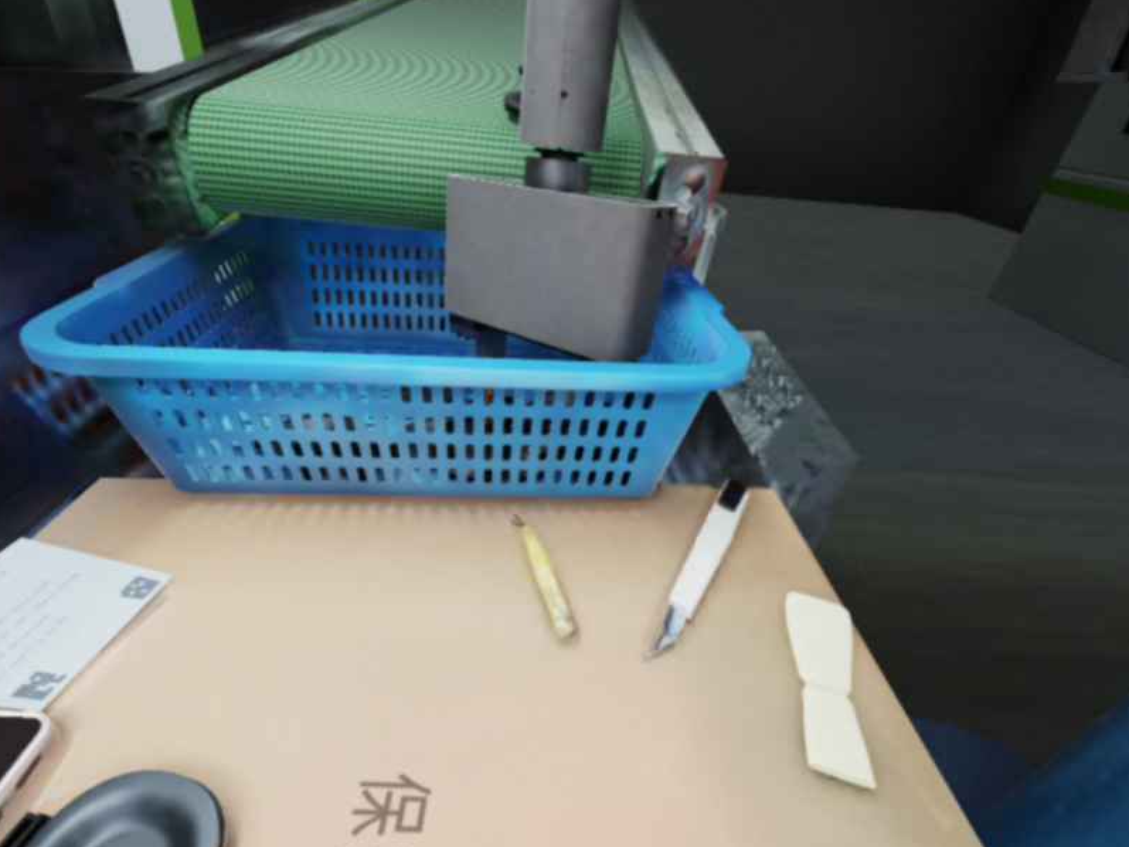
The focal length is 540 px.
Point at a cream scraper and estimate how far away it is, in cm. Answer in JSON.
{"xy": [825, 642], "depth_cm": 28.2}
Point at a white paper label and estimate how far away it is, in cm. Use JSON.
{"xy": [50, 636], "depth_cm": 25.4}
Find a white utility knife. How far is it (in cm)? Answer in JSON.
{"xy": [707, 543], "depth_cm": 33.2}
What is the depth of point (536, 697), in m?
0.250
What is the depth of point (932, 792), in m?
0.228
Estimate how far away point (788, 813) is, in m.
0.217
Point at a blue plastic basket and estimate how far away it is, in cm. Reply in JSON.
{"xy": [291, 302], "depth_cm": 53.6}
